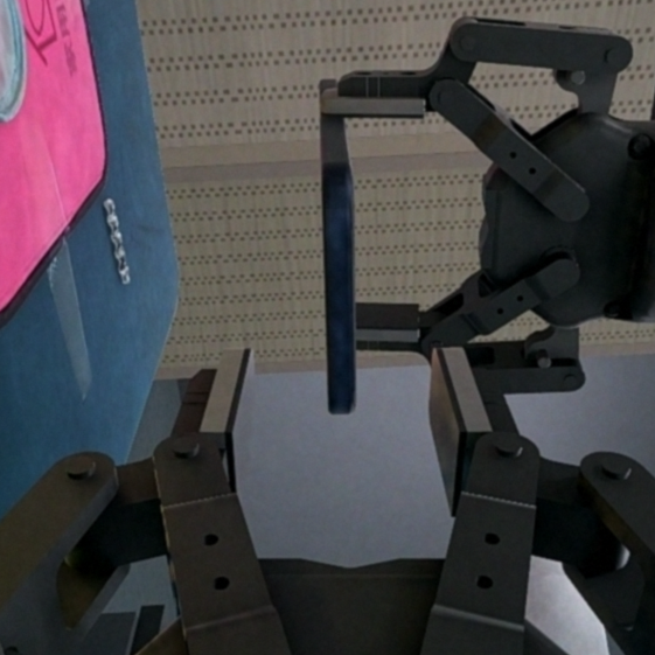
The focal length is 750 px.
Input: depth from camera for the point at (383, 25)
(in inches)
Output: Roughly 49.7 inches.
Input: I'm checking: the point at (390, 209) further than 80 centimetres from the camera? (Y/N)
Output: Y.
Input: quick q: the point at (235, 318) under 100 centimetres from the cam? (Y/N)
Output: N.
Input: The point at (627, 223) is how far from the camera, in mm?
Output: Roughly 271 millimetres.
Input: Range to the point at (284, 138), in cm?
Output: I'd say 139.5 centimetres.
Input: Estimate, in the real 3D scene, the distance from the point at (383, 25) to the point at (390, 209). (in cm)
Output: Estimated: 35.9 centimetres.
